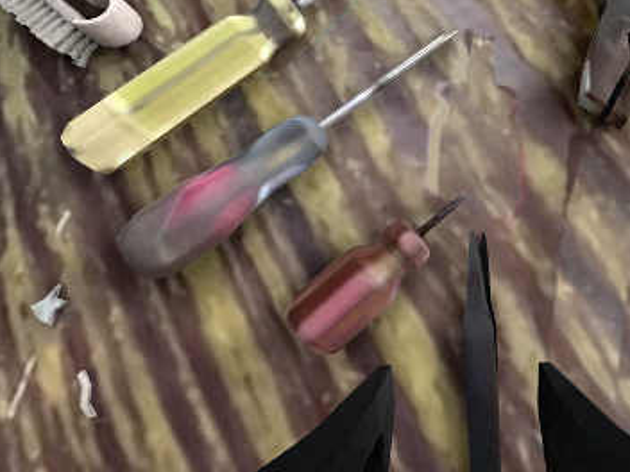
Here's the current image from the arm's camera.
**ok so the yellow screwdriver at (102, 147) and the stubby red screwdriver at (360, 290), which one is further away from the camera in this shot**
The yellow screwdriver.

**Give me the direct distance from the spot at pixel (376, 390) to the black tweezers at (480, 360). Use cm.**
6.0 cm.

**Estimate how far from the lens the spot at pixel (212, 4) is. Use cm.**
20.3 cm.

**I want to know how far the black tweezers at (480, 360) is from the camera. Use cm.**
13.8 cm.

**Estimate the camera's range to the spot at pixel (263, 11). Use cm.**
17.0 cm.

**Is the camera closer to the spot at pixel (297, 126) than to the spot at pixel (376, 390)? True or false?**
False.

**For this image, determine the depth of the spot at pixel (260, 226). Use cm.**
17.8 cm.

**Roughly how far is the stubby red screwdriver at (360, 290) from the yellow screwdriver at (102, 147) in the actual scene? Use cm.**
10.8 cm.

